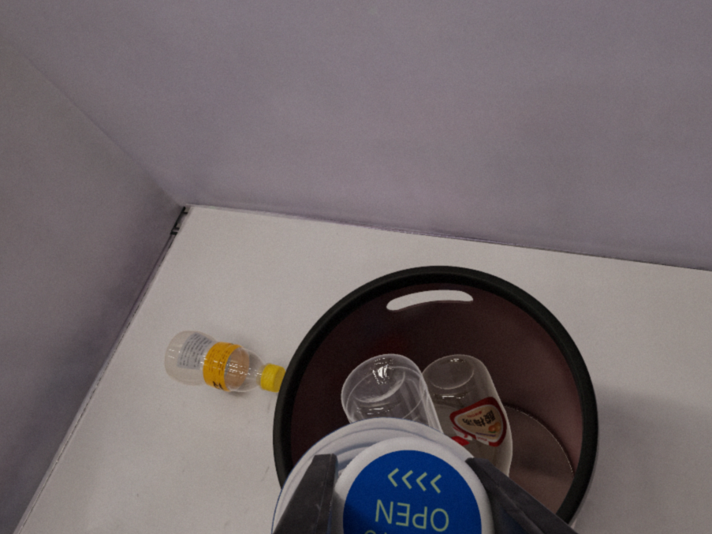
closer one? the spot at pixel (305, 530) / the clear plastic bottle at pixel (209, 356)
It's the spot at pixel (305, 530).
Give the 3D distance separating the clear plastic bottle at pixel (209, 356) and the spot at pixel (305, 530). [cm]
Estimated: 60.7cm.
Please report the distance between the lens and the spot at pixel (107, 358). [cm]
It's roughly 82.0cm from the lens.
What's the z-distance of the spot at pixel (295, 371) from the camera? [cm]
38.5cm, roughly.
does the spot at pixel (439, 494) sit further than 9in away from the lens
no
